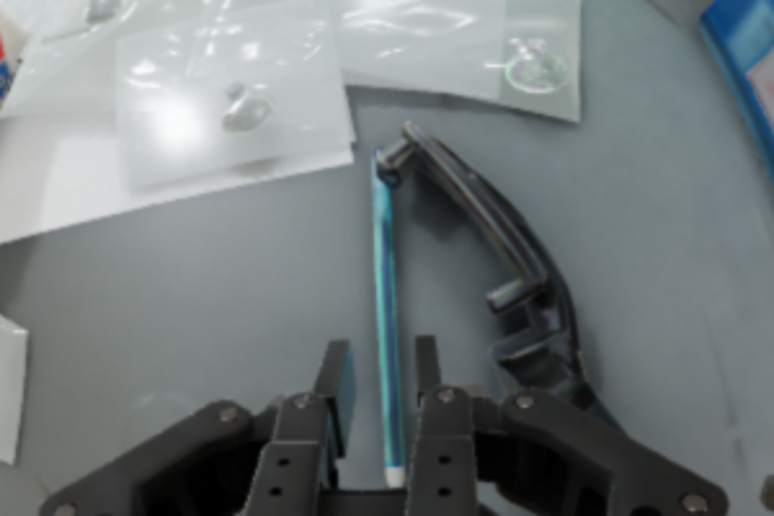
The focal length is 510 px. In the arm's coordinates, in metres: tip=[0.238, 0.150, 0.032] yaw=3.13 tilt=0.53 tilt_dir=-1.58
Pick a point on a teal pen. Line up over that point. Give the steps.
Teal pen: at (383, 207)
Spot straight below the gripper: (389, 367)
Offset right in the picture ~ -0.001 m
Offset up in the picture ~ 0.064 m
Picture right, in the arm's axes = (cos(yaw), sin(yaw)) = (cos(3.13), sin(3.13)) = (-1.000, 0.012)
Picture up, in the arm's axes = (-sin(yaw), cos(yaw)) = (-0.012, -1.000)
Move = offset right * picture right + offset up * picture up = -0.001 * (-1.000, 0.012) + 0.064 * (-0.012, -1.000) = (0.000, -0.064) m
New position = tip + move = (0.238, 0.150) + (0.000, -0.064) = (0.238, 0.086) m
Distance to move = sqrt(0.000**2 + (-0.064)**2) = 0.064 m
Lined up before moving (within 0.02 m)? 0.064 >= 0.02, so no
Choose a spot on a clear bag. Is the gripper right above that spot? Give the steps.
Clear bag: at (543, 3)
Spot straight below the gripper: (389, 367)
Offset right in the picture ~ 0.083 m
Offset up in the picture ~ 0.173 m
Picture right, in the arm's axes = (cos(yaw), sin(yaw)) = (cos(3.13), sin(3.13)) = (-1.000, 0.012)
Picture up, in the arm's axes = (-sin(yaw), cos(yaw)) = (-0.012, -1.000)
Move = offset right * picture right + offset up * picture up = 0.083 * (-1.000, 0.012) + 0.173 * (-0.012, -1.000) = (-0.085, -0.172) m
New position = tip + move = (0.238, 0.150) + (-0.085, -0.172) = (0.153, -0.022) m
Distance to move = sqrt((-0.085)**2 + (-0.172)**2) = 0.192 m
Lined up (within 0.02 m)? 0.192 >= 0.02, so no
